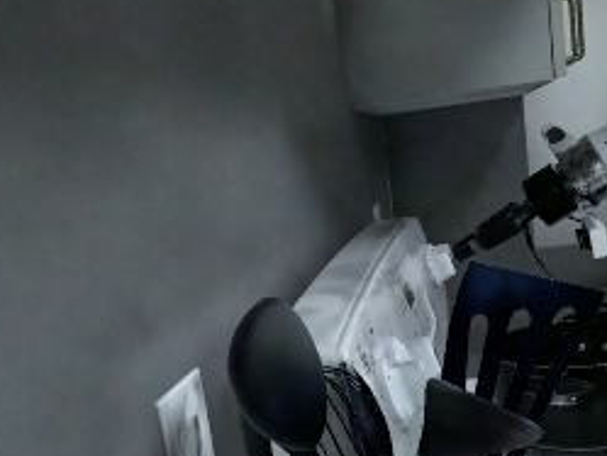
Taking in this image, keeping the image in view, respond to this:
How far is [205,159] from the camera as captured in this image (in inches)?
23.98

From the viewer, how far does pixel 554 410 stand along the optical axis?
97.4cm

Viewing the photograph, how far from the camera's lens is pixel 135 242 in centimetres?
47.7

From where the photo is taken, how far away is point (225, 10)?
0.698m

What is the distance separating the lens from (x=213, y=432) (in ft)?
1.821

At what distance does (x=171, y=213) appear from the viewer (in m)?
0.535

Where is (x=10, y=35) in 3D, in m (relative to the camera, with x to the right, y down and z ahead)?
(-0.124, -0.080, 0.382)

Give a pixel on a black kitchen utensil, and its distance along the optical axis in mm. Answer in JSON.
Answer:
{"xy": [471, 420], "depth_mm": 378}

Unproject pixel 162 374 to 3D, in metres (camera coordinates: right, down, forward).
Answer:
(-0.081, 0.084, 0.488)

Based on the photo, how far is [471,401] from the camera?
0.358m

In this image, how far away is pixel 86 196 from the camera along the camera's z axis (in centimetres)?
42.9

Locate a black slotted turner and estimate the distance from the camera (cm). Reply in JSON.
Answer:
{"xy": [520, 293], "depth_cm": 49.0}

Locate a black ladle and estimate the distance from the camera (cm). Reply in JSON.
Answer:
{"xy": [262, 393], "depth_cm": 41.3}
